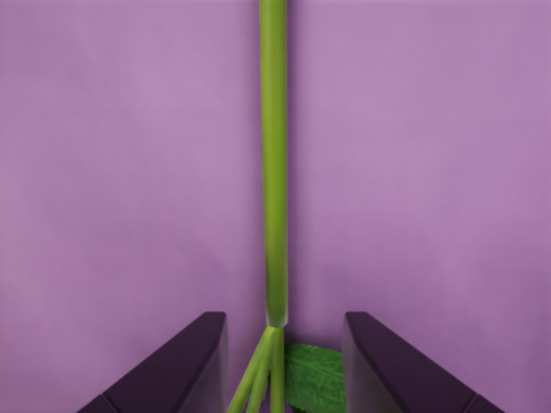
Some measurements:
Query: camera to the spot at pixel (132,226) distance pls
I need it in meters. A rough figure will do.
Result: 0.15
Query: Find the distance between the spot at pixel (124,339) and the camera. I need it in meters. A rough figure will do.
Result: 0.17
Query: Give the depth of the spot at pixel (145,166) relative to the camera. I need it in meters. A rough figure will do.
Result: 0.14
